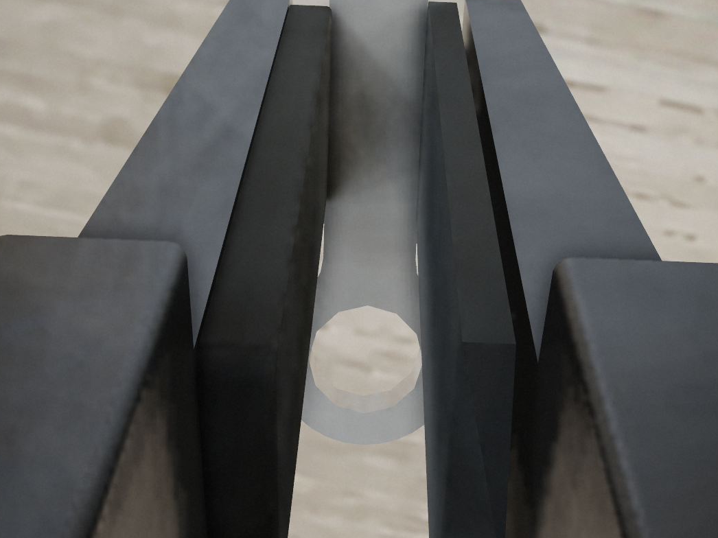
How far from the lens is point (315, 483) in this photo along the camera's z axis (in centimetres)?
27.7

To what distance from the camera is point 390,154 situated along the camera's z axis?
0.247ft

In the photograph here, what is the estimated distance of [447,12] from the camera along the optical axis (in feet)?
0.225

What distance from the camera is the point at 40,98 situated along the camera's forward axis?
0.842ft

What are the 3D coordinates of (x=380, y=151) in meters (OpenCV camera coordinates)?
(0.002, -0.009, 0.075)

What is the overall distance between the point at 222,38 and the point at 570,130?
0.078 feet

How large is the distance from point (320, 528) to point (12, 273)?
25.7cm

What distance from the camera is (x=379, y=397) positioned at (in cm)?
8.3

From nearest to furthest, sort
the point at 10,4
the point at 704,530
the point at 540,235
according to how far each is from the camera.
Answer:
the point at 704,530
the point at 540,235
the point at 10,4

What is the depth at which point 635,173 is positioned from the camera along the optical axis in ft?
0.844

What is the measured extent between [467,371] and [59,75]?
23.9 cm

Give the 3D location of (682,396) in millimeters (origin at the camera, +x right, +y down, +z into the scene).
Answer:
(9, 4, 28)

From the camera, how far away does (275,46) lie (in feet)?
0.207

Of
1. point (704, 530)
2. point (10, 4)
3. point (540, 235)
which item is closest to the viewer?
point (704, 530)

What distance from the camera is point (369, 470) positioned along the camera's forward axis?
27.6cm

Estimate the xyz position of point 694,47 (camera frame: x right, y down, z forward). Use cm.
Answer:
(8.5, -5.6, 25.0)

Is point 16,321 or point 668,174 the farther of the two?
point 668,174

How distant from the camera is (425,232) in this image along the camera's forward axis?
2.47 inches

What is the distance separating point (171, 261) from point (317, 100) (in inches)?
1.06

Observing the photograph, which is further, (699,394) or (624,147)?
(624,147)

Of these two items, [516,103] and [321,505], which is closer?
[516,103]
